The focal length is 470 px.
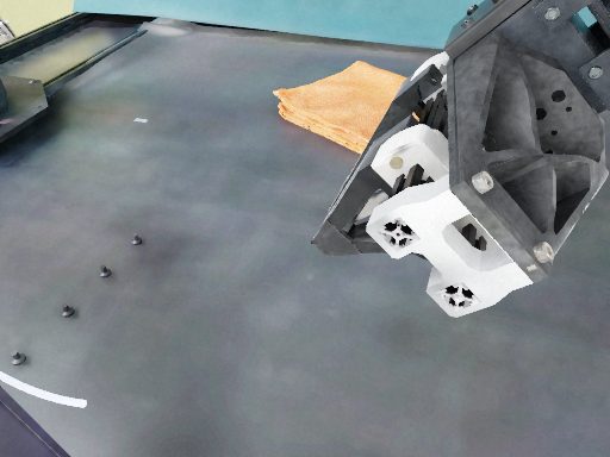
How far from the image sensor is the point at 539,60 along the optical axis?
0.155 m

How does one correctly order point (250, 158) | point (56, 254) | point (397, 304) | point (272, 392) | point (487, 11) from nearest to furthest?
point (487, 11)
point (272, 392)
point (397, 304)
point (56, 254)
point (250, 158)

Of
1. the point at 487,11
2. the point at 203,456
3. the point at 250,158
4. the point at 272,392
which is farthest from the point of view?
the point at 250,158

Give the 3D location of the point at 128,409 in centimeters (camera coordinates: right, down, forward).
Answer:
(-10.4, 10.6, 27.8)

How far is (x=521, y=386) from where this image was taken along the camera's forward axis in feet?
0.931

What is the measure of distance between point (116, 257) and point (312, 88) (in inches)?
12.76

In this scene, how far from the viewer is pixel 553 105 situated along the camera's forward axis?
0.530ft

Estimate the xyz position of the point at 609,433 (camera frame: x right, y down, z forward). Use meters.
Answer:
(0.167, 0.113, 0.261)

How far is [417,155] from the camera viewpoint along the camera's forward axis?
163 millimetres

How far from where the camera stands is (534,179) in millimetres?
147

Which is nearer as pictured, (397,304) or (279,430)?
(279,430)

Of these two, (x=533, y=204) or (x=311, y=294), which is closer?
(x=533, y=204)

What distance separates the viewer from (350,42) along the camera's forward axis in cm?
72.7

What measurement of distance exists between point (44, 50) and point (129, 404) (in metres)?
0.680

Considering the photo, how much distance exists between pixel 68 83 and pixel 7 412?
656 millimetres

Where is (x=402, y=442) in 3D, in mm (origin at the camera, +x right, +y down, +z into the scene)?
(53, 117, 260)

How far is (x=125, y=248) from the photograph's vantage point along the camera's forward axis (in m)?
0.386

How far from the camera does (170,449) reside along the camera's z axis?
26.0 cm

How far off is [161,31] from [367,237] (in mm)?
675

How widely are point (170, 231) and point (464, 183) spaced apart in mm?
315

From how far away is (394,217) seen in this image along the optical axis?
0.142m

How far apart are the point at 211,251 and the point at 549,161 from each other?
0.279m

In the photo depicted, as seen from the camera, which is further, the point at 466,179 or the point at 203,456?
the point at 203,456
